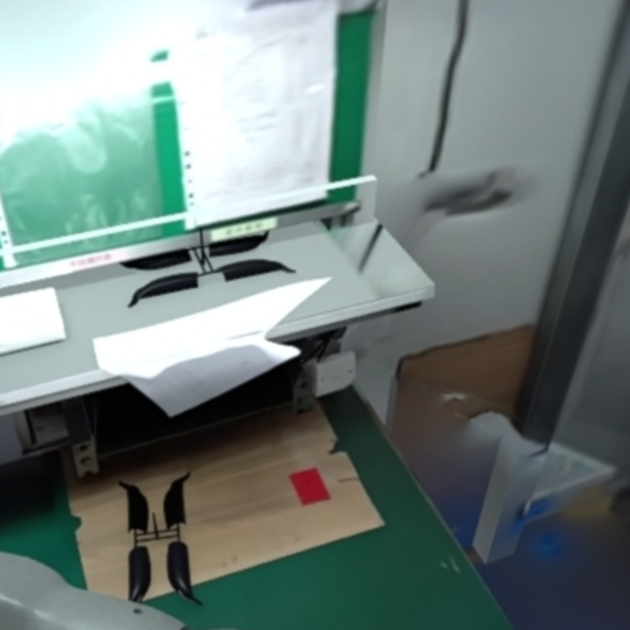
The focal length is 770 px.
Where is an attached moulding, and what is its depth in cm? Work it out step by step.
Pixel: (180, 583)
Endpoints: (172, 541), (187, 600)
Size in the image = √((187 − 172)² + (600 − 541)²) = 61 px
Actual size ≈ 10.0 cm
Depth = focal length × actual size / size in the image = 770 × 10.0 / 61 = 126.2 cm
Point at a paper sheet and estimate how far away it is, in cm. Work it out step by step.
Pixel: (191, 359)
Endpoints: (211, 309), (232, 387)
Size in the image = √((232 − 211)² + (387 − 309)²) = 81 px
Actual size ≈ 11.5 cm
Depth = focal length × actual size / size in the image = 770 × 11.5 / 81 = 109.3 cm
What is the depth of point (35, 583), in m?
0.87
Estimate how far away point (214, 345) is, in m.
1.06
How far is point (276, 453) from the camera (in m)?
1.42
